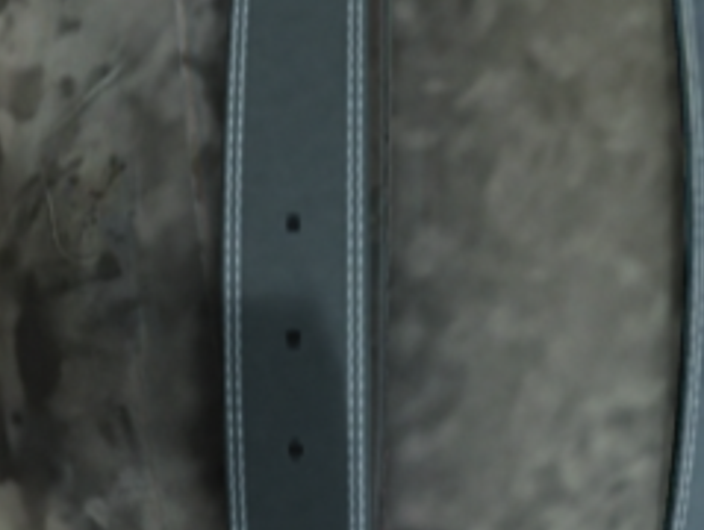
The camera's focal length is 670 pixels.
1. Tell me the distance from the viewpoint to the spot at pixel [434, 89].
156 millimeters.
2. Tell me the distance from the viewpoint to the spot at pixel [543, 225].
155 millimeters.
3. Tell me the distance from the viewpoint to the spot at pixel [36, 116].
158 millimeters.
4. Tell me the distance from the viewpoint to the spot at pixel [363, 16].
151 millimeters.
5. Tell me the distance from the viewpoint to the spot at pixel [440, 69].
156 millimeters.
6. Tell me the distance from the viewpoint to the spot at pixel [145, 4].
157 millimeters.
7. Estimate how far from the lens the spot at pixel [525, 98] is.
155 millimeters.
